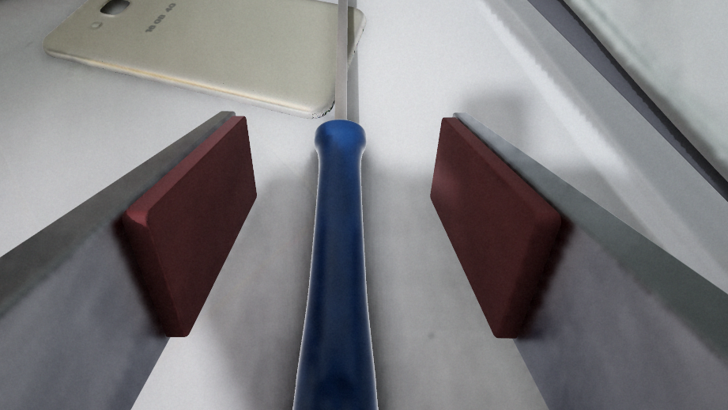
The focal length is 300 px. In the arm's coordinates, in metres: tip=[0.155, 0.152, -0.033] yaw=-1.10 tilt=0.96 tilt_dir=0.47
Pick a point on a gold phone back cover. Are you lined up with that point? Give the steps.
Gold phone back cover: pixel (202, 25)
Going straight down, the gripper lands at: (343, 189)
Offset right in the picture ~ -0.073 m
Offset up in the picture ~ 0.097 m
Picture right, in the arm's axes = (cos(yaw), sin(yaw)) = (cos(-1.10), sin(-1.10)) = (0.454, -0.891)
Picture up, in the arm's axes = (-sin(yaw), cos(yaw)) = (0.891, 0.454)
Move = offset right * picture right + offset up * picture up = -0.073 * (0.454, -0.891) + 0.097 * (0.891, 0.454) = (0.053, 0.109) m
New position = tip + move = (0.155, 0.152) + (0.053, 0.109) = (0.208, 0.261) m
Distance to move = sqrt(0.053**2 + 0.109**2) = 0.121 m
Lined up (within 0.02 m)? 0.121 >= 0.02, so no
